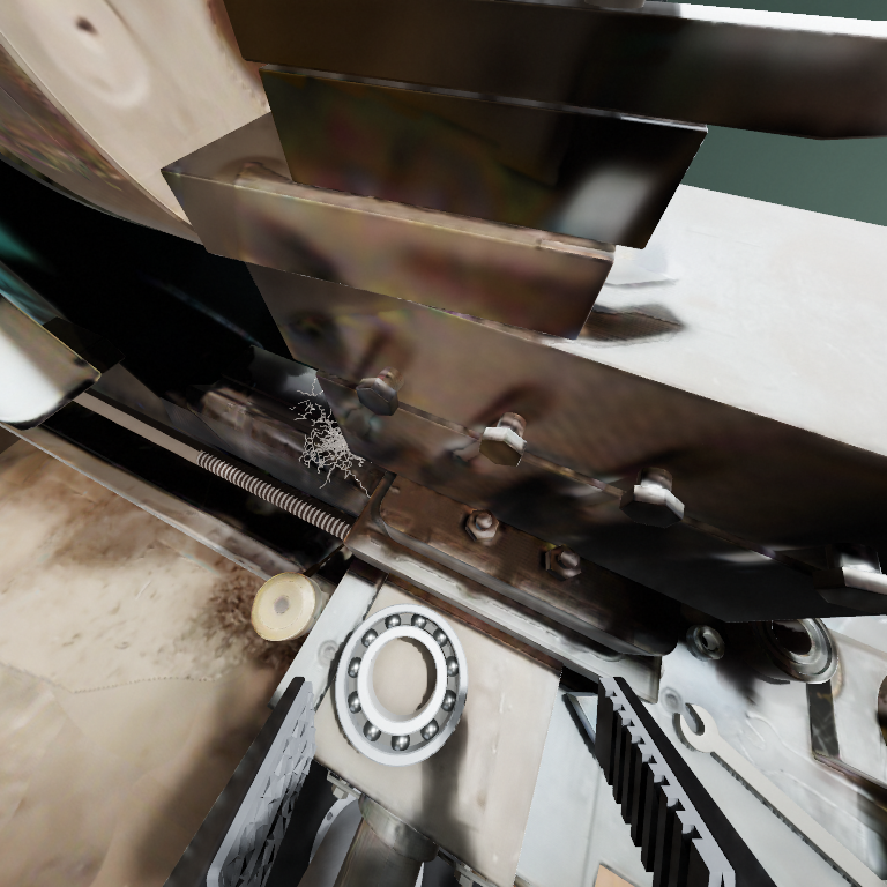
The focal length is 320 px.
**Question:** Before grasping, in my camera's picture, do I need to go up or down to point straight at the silver ball bearing seen at (380, 740)?
**Answer:** down

**Question:** Tell me the sideways offset of the small round nut seen at (718, 648) relative to the end effector. (in millimetres)
**Answer:** right by 171

**Question:** Give me the in-plane correction for aiming the gripper at the small steel spanner seen at (720, 748). (in millimetres)
**Answer:** right by 153 / down by 105

**Question:** Is the silver ball bearing seen at (380, 740) leftward or rightward of the gripper?
**Answer:** left

